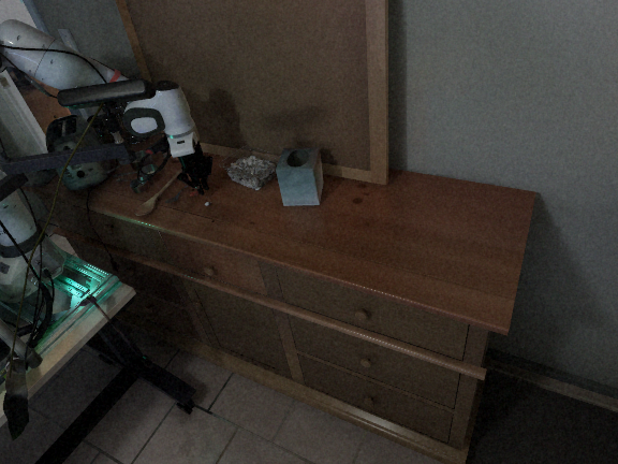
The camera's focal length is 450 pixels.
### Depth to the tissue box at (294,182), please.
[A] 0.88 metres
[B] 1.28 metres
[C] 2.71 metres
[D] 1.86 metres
B

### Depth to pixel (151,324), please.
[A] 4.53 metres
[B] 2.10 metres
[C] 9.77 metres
B

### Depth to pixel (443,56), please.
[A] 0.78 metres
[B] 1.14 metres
B

